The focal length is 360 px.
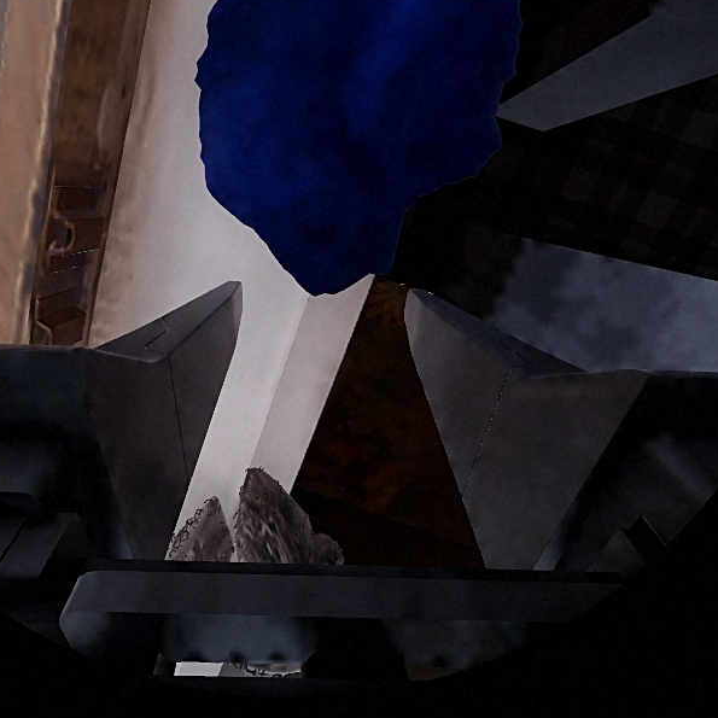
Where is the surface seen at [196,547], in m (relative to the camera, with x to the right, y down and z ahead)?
(-0.072, 0.069, 0.163)

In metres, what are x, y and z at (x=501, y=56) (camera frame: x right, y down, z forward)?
(0.038, -0.088, 0.090)

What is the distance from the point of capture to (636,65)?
0.467 meters

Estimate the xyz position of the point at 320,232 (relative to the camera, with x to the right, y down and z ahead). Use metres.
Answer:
(-0.014, -0.042, 0.102)

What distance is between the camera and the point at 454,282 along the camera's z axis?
0.716 meters

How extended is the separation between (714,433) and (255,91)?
0.393 feet

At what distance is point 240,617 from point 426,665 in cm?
3.0

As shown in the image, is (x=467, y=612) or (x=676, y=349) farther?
(x=676, y=349)

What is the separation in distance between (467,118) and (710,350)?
26.6cm

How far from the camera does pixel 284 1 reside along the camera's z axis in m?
0.075

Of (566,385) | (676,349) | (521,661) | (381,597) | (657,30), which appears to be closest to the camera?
(521,661)

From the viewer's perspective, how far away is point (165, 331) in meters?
0.070

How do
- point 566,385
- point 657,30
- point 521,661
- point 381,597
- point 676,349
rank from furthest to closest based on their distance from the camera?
point 657,30 > point 676,349 > point 566,385 > point 381,597 > point 521,661

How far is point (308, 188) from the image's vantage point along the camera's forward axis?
0.299ft

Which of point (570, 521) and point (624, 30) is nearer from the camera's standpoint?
point (570, 521)

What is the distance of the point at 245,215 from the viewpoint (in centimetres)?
10.1

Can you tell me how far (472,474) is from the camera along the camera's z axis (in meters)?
0.092

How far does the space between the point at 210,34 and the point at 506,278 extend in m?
0.515

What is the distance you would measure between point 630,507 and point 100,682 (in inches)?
2.53

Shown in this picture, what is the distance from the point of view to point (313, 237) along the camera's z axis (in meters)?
0.102

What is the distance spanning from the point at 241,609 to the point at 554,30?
872mm

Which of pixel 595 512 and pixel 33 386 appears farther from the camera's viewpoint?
pixel 595 512

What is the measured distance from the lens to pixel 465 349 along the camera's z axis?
3.43 inches
